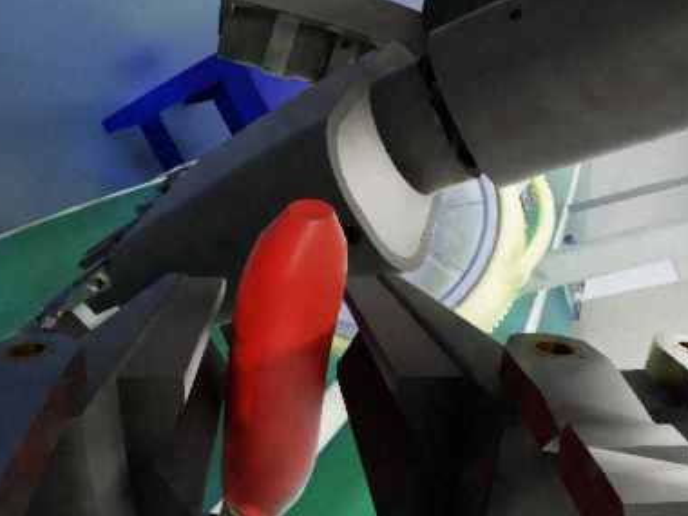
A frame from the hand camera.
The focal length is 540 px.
- How far away does point [303, 15] sit from the point where this was shot? Use a full sentence.
- Looking through the camera, point [303, 15] is about 274 millimeters away.
- Please compute the straight-line distance between point [303, 15] and point [439, 312]. Use a full sentence.
- As the crow flies, point [303, 15] to point [439, 312] is 240 millimeters.
- Need to know the nearer one: point [191, 239] or point [279, 19]. Use a full sentence.
- Between point [191, 239] and point [279, 19], the one more in the foreground is point [191, 239].
- Is distance camera to point [219, 256] smaller than 170 millimeters?
- Yes
- Work out how far point [122, 250] is from the camera's viewpoint. Use a full sentence.
- Point [122, 250] sits 162 millimeters from the camera.
- Which one is closer up, point [6, 209] or point [439, 312]? Use a full sentence.
- Comparing point [6, 209] and point [439, 312], the smaller distance from the camera belongs to point [439, 312].
- I want to know how far point [219, 256] is from point [279, 19]. Use a full sentence.
- From point [219, 256] to point [279, 19] it is 204 millimeters.
